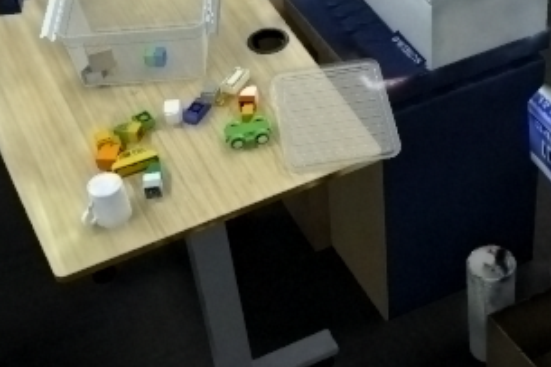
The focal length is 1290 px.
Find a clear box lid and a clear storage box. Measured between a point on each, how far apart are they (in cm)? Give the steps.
Clear box lid: pixel (338, 102), depth ≈ 273.5 cm
Clear storage box: pixel (105, 44), depth ≈ 271.8 cm
Difference in the image plane ≈ 50.4 cm
Depth difference = 273.5 − 271.8 = 1.7 cm
Distance = √(difference in the image plane² + depth difference²) = √(50.4² + 1.7²) = 50.4 cm
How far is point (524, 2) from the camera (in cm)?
296.4
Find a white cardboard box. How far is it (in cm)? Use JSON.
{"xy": [434, 33], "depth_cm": 288.4}
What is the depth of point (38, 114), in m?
2.748
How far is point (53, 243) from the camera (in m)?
2.467
